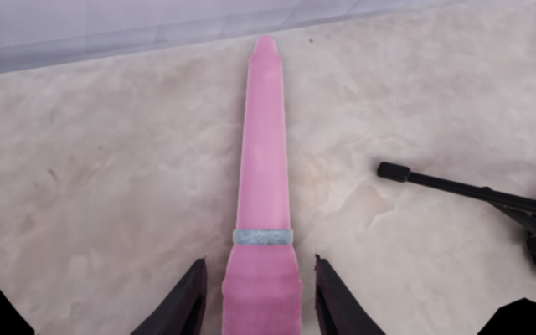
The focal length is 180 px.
<question>For a straight-on approach to point (523, 141), what lateral and vertical repositioning does the gripper need first in cm? A rough figure will do.</question>
<answer>22cm right and 5cm up</answer>
<question>For a straight-on approach to the black tripod stand at (510, 203), what lateral and vertical repositioning does the gripper need first in cm? A rough figure will do.</question>
<answer>14cm right and 4cm up</answer>
<question>For a straight-on approach to point (158, 80), what lateral and vertical repositioning does the gripper need first in cm? A rough figure will do.</question>
<answer>10cm left and 9cm up</answer>
